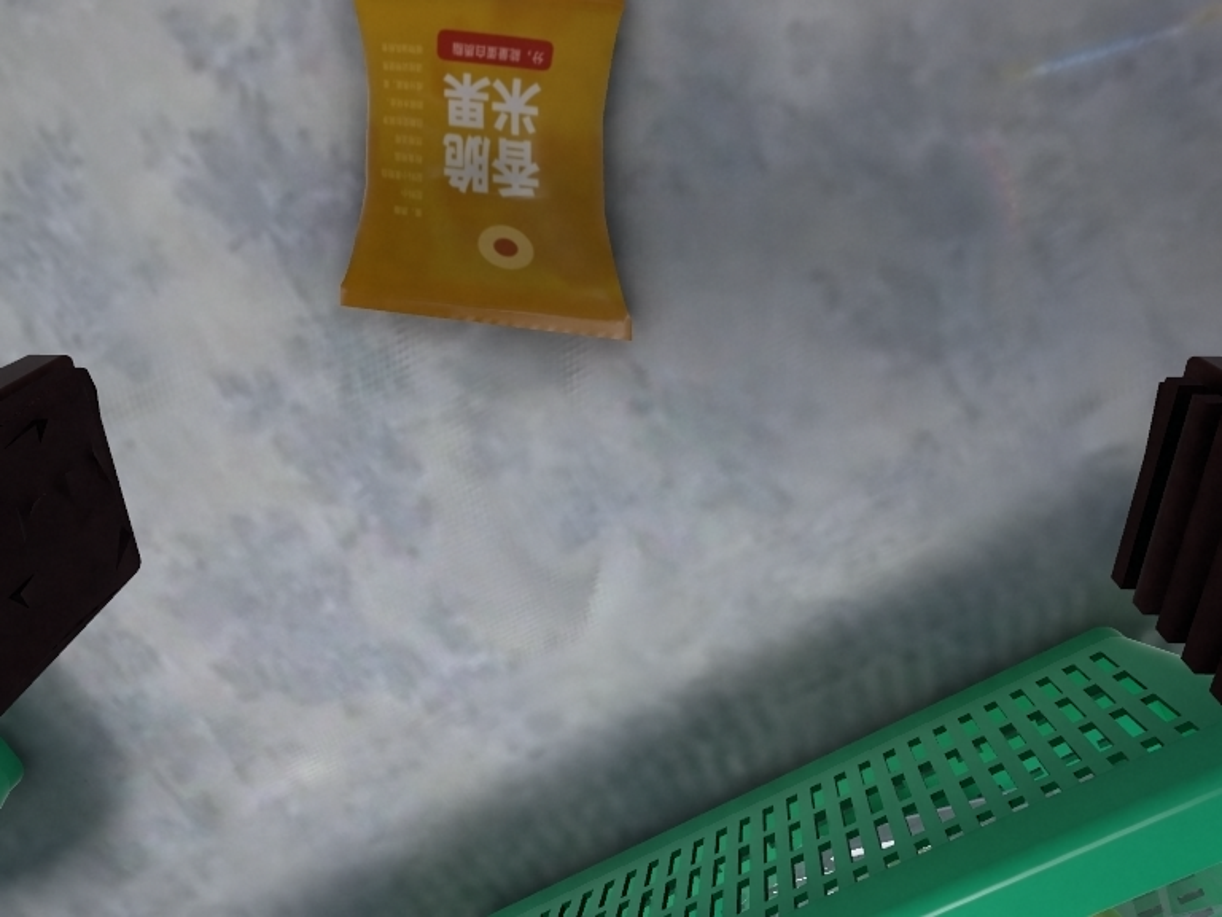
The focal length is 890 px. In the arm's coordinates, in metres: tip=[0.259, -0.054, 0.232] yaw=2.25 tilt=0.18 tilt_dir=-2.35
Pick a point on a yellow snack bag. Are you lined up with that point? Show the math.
Yellow snack bag: at (457, 120)
Where the gripper would land: (646, 313)
Offset right in the picture ~ -0.042 m
Offset up in the picture ~ 0.044 m
Picture right, in the arm's axes = (cos(yaw), sin(yaw)) = (cos(2.25), sin(2.25)) = (-0.628, 0.778)
Picture up, in the arm's axes = (-sin(yaw), cos(yaw)) = (-0.778, -0.628)
Move = offset right * picture right + offset up * picture up = -0.042 * (-0.628, 0.778) + 0.044 * (-0.778, -0.628) = (-0.008, -0.060) m
Target = tip + move = (0.259, -0.054) + (-0.008, -0.060) = (0.251, -0.114) m
Length of the move = sqrt((-0.008)**2 + (-0.060)**2) = 0.061 m
Lined up (within 0.02 m)? 0.061 >= 0.02, so no
